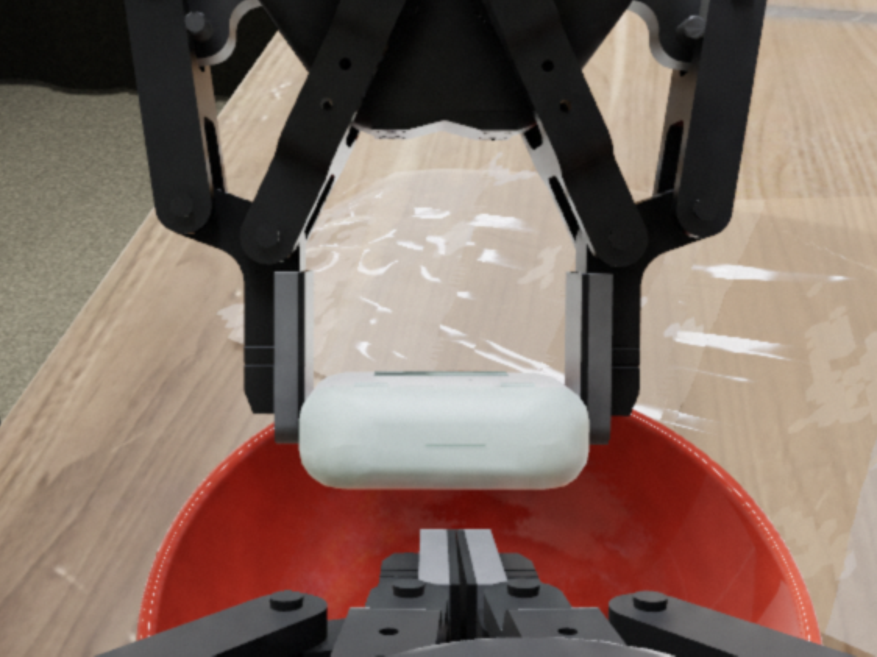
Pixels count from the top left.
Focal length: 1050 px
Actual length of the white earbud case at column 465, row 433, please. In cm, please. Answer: 5.7
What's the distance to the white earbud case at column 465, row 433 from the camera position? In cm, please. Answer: 20.4
